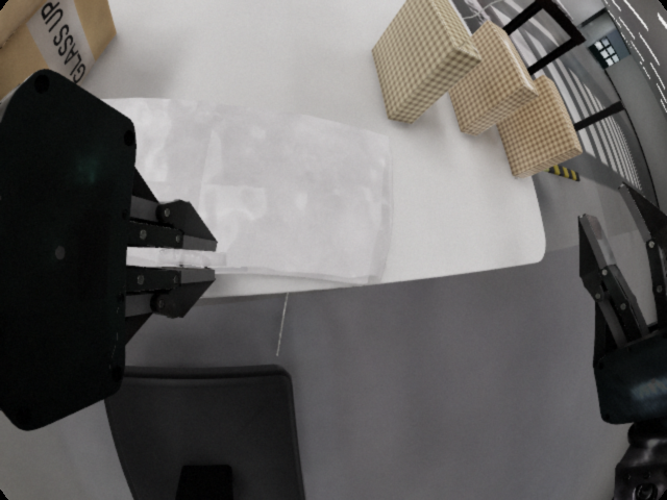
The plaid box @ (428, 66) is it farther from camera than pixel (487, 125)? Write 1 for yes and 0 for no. 0
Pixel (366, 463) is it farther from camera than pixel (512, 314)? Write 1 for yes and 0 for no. 0
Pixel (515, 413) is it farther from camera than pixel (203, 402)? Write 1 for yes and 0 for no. 1
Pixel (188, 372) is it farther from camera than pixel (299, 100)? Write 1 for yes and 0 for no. 1
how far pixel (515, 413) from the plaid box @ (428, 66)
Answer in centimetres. 192 cm
